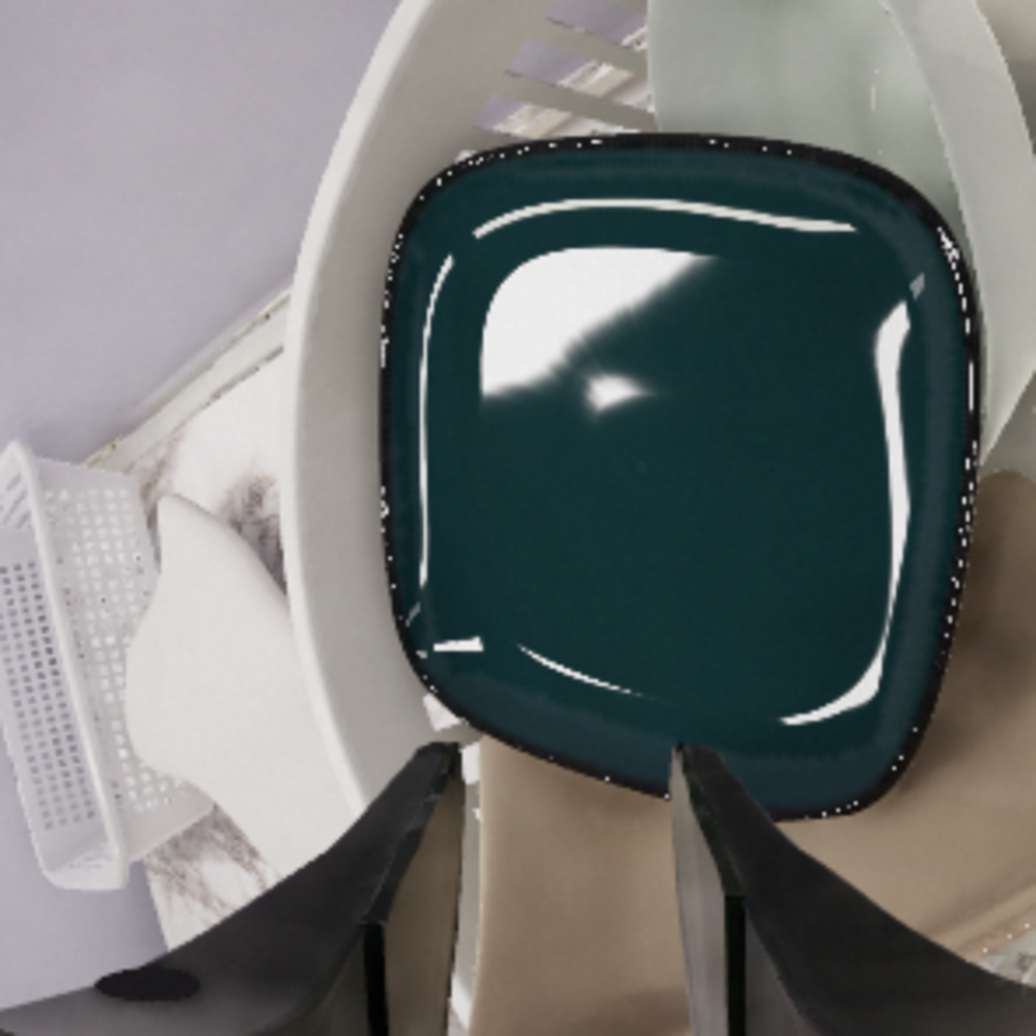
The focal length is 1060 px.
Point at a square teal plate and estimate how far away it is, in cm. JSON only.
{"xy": [677, 414], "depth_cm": 29.7}
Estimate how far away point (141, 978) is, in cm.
7.0
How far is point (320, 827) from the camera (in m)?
0.582
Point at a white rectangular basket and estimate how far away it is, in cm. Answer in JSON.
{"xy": [110, 824], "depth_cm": 68.9}
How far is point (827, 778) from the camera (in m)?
0.286
